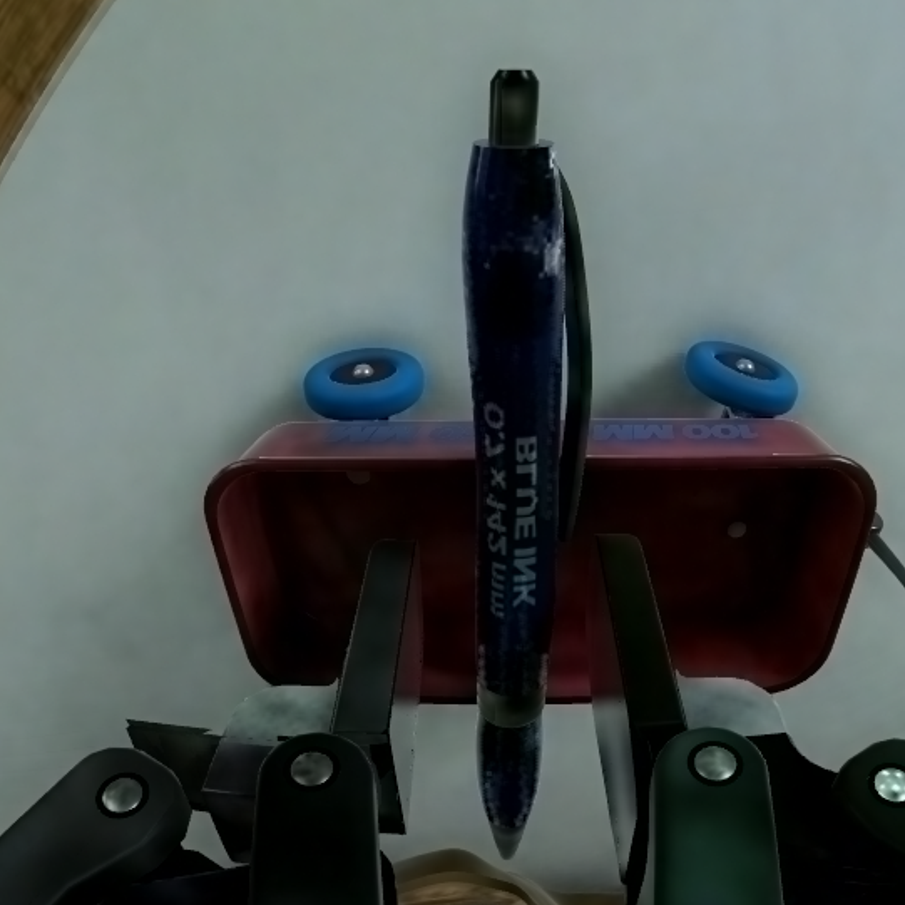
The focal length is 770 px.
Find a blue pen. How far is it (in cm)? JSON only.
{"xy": [526, 323], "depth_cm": 8.0}
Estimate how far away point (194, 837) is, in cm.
22.7
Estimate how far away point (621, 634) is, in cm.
9.0
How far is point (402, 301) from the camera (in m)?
0.136
